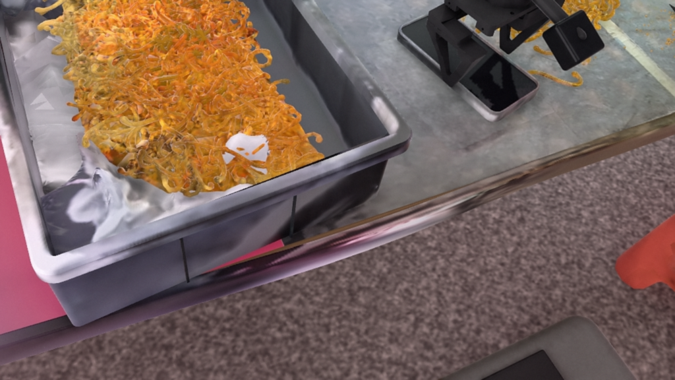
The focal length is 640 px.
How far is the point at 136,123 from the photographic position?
0.547 m

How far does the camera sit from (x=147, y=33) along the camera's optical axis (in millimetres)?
604

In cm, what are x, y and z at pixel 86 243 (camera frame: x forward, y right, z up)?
(47.2, -18.7, -3.9)

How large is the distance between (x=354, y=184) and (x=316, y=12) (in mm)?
175

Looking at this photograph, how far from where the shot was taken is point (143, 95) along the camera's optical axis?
56.4cm

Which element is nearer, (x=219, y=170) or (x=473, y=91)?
(x=219, y=170)

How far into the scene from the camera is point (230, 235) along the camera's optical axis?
1.692 feet

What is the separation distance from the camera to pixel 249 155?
1.779ft

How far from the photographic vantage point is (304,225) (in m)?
0.571

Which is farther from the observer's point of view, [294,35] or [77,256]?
[294,35]

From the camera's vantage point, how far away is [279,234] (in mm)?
559

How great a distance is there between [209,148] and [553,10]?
335 mm

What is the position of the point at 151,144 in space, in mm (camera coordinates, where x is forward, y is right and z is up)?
(536, -156, 39)

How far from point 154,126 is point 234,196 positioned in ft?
0.442

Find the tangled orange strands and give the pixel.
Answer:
(215, 167)

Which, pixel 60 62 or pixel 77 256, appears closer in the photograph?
pixel 77 256

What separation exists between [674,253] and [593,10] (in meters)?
0.742

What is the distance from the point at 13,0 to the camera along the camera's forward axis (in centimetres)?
65.3
